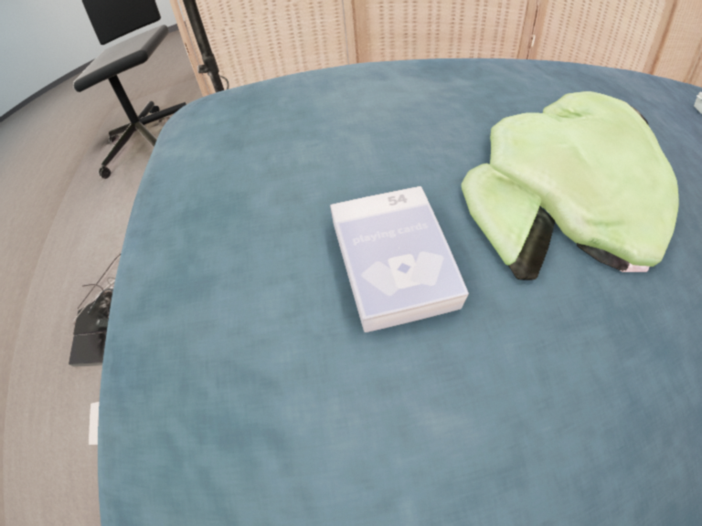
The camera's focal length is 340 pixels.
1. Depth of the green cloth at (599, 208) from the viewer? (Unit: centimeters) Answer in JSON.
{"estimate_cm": 18.7}
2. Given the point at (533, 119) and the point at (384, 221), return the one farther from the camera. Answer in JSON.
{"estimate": "point at (533, 119)"}
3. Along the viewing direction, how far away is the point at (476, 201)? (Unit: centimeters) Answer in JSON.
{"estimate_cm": 20.5}
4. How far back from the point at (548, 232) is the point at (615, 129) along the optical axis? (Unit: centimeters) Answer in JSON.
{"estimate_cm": 3.1}
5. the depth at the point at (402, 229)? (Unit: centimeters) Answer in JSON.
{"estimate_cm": 18.4}
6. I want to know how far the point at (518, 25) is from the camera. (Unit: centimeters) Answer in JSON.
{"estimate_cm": 68.6}
